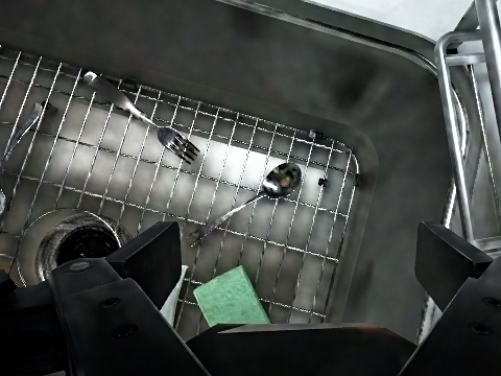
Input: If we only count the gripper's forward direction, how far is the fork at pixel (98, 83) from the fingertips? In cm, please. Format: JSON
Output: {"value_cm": 33.9}
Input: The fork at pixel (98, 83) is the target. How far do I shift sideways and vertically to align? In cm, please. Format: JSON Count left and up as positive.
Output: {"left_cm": 26.0, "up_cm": 8.9}
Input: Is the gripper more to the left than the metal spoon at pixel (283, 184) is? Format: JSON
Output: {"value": false}
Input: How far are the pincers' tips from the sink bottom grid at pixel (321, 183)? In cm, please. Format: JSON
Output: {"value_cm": 32.4}
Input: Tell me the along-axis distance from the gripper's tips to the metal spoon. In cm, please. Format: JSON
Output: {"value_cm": 31.3}
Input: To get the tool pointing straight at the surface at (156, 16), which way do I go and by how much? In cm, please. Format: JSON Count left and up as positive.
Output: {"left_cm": 13.1, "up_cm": 13.8}
